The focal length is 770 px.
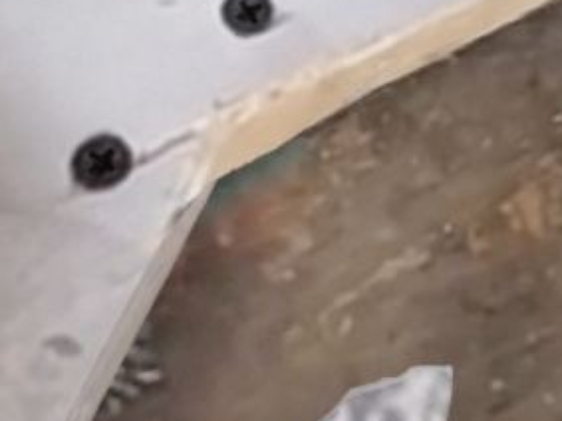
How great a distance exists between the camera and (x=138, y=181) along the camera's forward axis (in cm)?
11.6

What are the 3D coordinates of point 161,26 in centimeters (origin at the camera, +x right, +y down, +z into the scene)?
(-1.8, -2.9, 12.1)

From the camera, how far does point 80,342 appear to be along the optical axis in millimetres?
112

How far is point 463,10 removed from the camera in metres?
0.12

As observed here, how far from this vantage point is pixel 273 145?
0.12 m

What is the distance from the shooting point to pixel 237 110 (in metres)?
0.12

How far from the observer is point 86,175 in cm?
11.7

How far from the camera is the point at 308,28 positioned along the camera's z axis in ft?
0.39

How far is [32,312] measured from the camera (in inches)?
4.46

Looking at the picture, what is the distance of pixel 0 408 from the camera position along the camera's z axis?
11.1cm

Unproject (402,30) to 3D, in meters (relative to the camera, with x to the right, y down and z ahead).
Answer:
(0.019, -0.028, 0.118)

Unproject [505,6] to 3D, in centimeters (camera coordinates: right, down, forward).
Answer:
(4.0, -3.6, 13.2)
